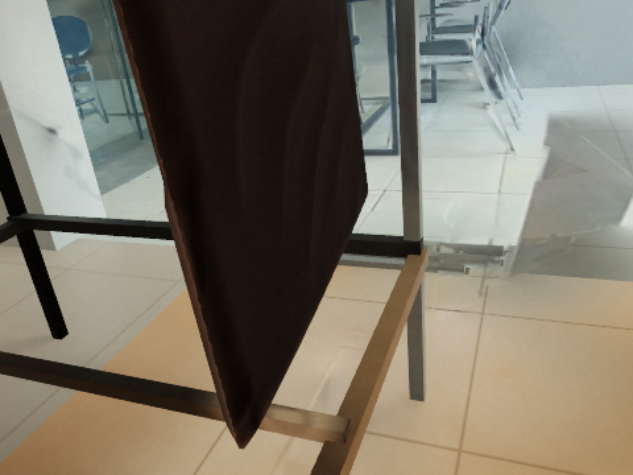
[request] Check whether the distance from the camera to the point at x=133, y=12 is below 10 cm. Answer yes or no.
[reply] no
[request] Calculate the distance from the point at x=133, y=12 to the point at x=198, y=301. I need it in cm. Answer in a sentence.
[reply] A straight line from the point at x=133, y=12 to the point at x=198, y=301 would be 10.9 cm long.
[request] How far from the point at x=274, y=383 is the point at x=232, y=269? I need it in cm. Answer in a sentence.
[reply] The point at x=274, y=383 lies at a distance from the point at x=232, y=269 of about 7.1 cm.
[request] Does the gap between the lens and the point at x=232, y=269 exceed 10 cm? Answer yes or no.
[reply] yes
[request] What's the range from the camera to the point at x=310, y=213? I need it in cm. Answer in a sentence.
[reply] Seen from the camera, the point at x=310, y=213 lies at a depth of 32.9 cm.
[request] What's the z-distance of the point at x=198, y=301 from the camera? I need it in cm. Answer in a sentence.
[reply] The image puts the point at x=198, y=301 at a depth of 22.1 cm.
